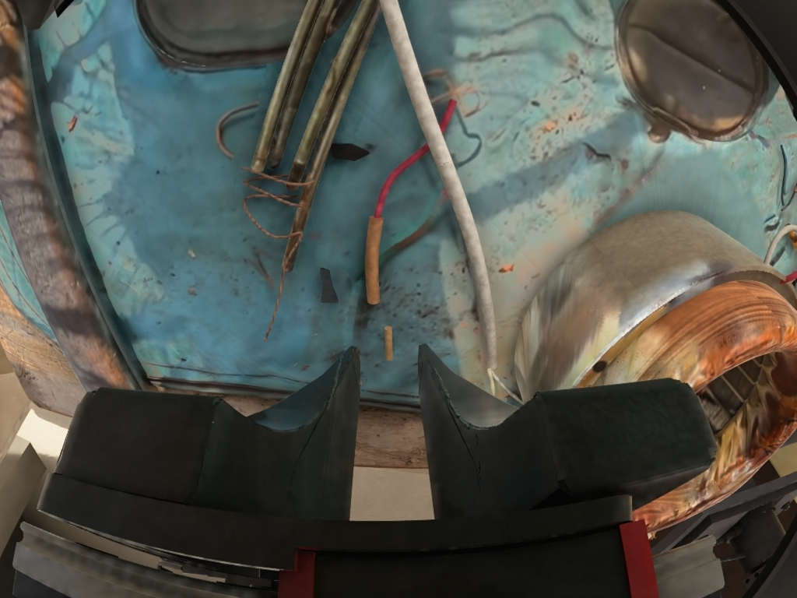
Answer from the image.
Question: gripper pushed 0.037 m where it points... still short of point [560, 204]?
Answer: no

Question: How far from the tips of my gripper is the black scrap at [352, 153] in m? A rough figure will do.
Answer: 0.07

Question: If I'm looking through this camera, how far away is point [426, 121] in m? A rough figure will do.
Answer: 0.11

Question: Is the arm lined up on point [426, 121], give or take 0.03 m?
Answer: no

Question: How much further along its pointing direction must the tool tip go to reach the level of point [765, 114] in m? A rough figure will do.
Answer: 0.04

Question: how much do we shift the wrist sideways to center the fingers on point [560, 204]
In m, please. A rough figure will do.
Answer: 0.06 right

Question: Lateral offset, tool tip to point [765, 114] in m? A rough figure will do.
Answer: 0.16 right

